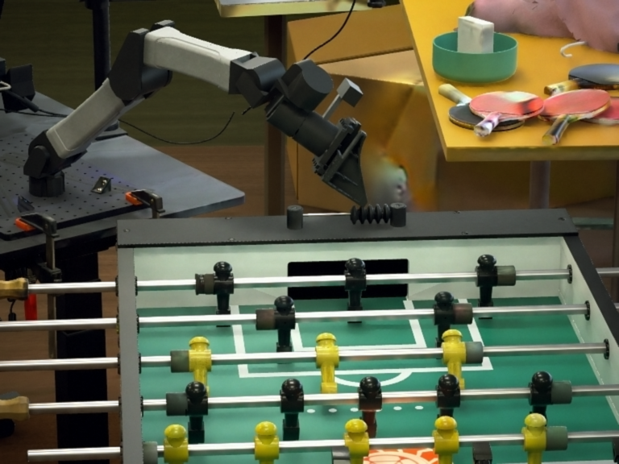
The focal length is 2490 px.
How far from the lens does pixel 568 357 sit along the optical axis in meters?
3.795

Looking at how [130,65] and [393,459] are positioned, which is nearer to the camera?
[393,459]

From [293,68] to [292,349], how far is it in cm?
44.1

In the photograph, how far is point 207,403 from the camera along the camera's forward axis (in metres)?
3.435

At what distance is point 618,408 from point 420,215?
0.614 metres

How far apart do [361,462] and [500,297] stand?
2.499 ft

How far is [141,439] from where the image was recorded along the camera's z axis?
10.705ft

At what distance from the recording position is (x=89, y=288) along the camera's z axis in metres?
3.849

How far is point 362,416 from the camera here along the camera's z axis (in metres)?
3.483

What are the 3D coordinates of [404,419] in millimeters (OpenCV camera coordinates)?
(136, 270, 3583)

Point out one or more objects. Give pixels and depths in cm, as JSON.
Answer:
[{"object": "teal bowl", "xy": [484, 69], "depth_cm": 501.5}, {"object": "red paddle", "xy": [577, 104], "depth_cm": 482.2}, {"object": "foosball stick", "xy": [438, 312], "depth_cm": 374.2}]

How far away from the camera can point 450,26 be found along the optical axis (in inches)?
214.54

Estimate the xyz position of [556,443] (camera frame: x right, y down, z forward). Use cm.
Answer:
(33.0, 28.3, 333.2)

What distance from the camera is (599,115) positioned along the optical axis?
4.804 metres

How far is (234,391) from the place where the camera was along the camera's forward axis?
3.671 meters

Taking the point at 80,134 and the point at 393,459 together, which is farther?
the point at 80,134

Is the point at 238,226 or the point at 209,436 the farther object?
the point at 238,226

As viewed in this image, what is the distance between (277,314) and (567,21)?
1828mm
